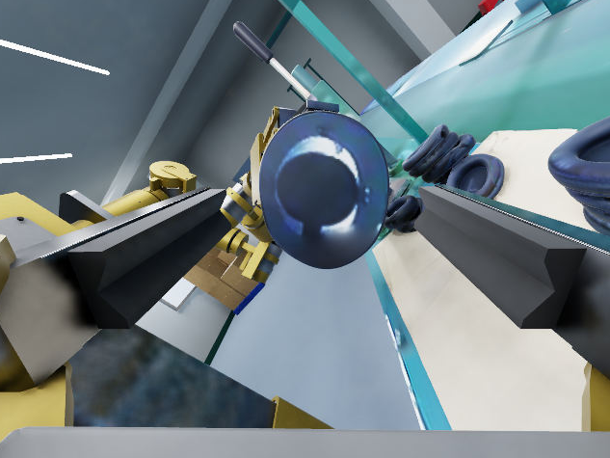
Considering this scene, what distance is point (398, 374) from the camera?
1.14 meters

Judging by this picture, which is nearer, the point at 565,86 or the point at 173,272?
the point at 173,272

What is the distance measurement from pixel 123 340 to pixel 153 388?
86 millimetres

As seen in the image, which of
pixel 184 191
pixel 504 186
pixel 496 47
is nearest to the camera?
pixel 504 186

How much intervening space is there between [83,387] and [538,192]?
0.63 m

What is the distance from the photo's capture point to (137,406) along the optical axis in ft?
1.12

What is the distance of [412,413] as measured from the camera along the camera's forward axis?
973mm

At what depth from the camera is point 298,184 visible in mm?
143

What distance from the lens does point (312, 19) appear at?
0.59m

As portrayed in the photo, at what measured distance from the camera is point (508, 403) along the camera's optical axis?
0.614 feet

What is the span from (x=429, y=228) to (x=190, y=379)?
458mm

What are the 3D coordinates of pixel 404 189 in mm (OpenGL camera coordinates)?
(246, 98, -561)

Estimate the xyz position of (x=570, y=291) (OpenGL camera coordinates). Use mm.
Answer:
(56, -13, -47)

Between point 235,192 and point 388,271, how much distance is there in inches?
13.10

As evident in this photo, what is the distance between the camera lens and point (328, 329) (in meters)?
1.93

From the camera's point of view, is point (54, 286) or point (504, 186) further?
point (504, 186)

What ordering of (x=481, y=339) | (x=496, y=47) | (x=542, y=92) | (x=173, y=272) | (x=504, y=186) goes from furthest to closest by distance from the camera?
(x=496, y=47), (x=542, y=92), (x=504, y=186), (x=481, y=339), (x=173, y=272)

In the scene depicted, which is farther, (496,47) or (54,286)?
(496,47)

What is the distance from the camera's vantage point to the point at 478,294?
0.873 ft

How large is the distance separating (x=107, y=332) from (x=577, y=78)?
84.6 cm

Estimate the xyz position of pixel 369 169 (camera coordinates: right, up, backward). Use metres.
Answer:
(0.040, 0.036, -0.138)

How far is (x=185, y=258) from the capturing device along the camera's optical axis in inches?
3.25

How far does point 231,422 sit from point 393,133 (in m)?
1.23
